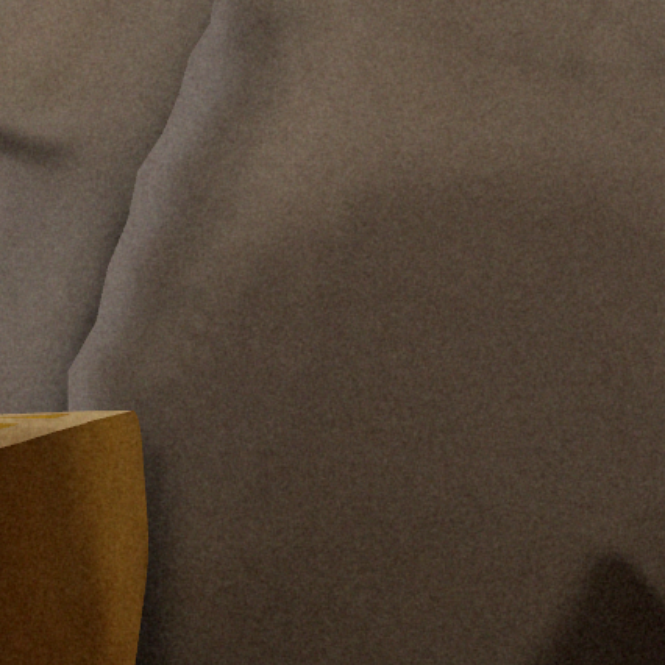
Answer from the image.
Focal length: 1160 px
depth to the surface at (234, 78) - 5.7in
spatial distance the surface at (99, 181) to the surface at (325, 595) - 2.8in
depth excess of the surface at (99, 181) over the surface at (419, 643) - 1.9in
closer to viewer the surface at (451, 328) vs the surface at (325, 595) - the surface at (325, 595)
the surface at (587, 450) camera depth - 4.5in
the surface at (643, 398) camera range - 4.7in
